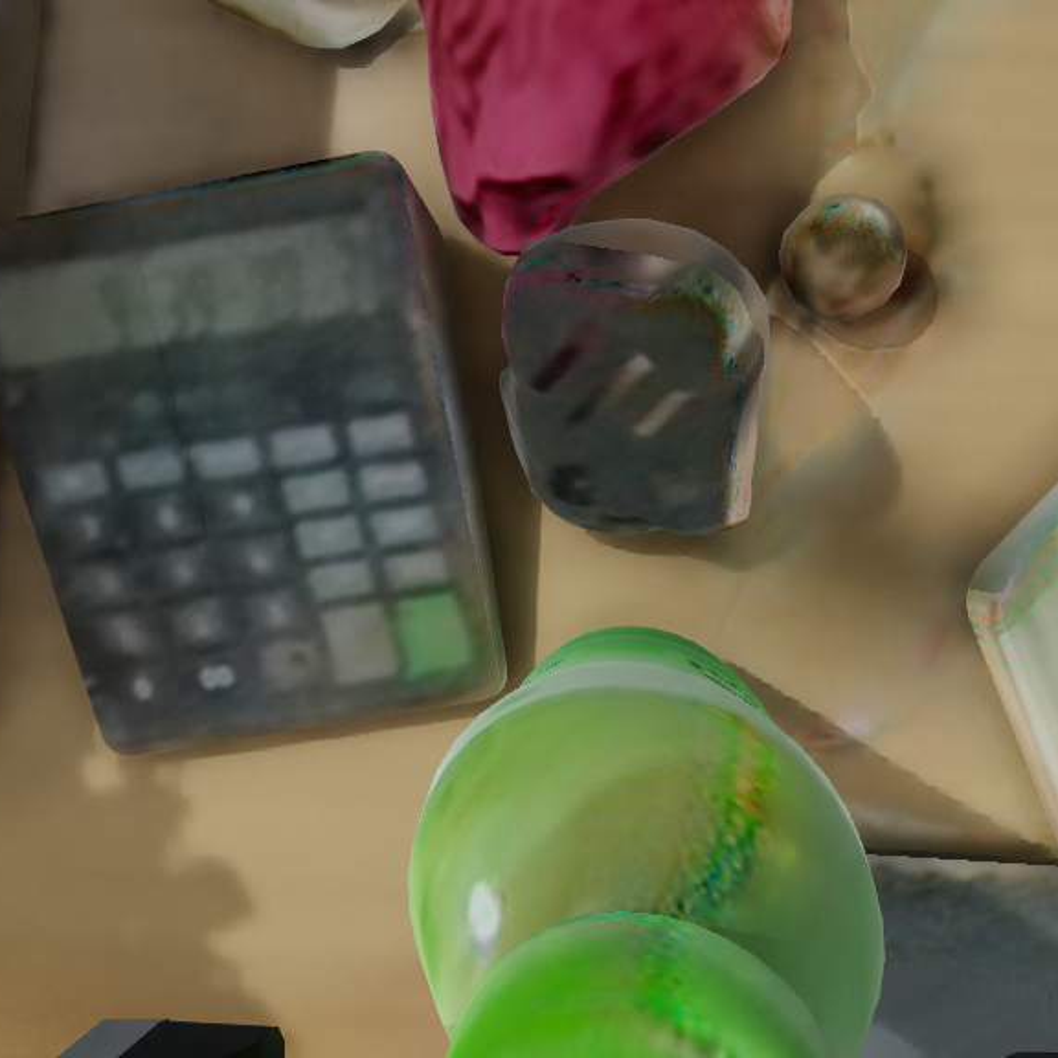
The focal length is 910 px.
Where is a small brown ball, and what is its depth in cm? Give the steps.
Pixel: (866, 245)
Endpoints: (786, 287), (900, 224)
Size in pixels = √((900 − 786)² + (287 − 224)²) = 130 px
Actual size ≈ 3.7 cm
Depth = focal length × actual size / size in pixels = 910 × 3.7 / 130 = 25.9 cm
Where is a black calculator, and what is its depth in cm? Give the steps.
Pixel: (278, 517)
Endpoints: (182, 185), (287, 732)
Size in pixels = √((287 − 182)² + (732 − 185)²) = 557 px
Actual size ≈ 15.3 cm
Depth = focal length × actual size / size in pixels = 910 × 15.3 / 557 = 25.0 cm
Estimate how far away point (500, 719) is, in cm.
13.1
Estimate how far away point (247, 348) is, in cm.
24.4
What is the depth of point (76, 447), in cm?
24.9
